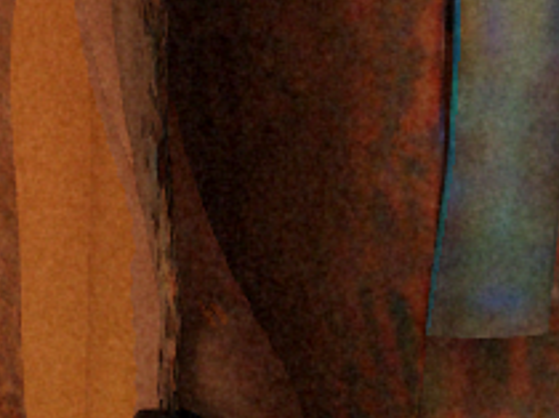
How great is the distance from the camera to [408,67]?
0.106m

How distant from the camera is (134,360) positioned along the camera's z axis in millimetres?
116

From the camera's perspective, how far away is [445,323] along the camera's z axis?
0.113 m

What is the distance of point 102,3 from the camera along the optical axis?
0.091 metres

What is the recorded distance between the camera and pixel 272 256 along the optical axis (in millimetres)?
118

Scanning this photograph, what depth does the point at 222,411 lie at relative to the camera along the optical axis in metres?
0.089

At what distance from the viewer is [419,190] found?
0.359 feet

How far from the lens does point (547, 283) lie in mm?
108

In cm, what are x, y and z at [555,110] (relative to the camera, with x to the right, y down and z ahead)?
(2.8, -1.0, 10.3)

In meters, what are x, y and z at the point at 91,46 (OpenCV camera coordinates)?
(-0.018, -0.016, 0.094)

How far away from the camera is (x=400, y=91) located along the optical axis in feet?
0.352
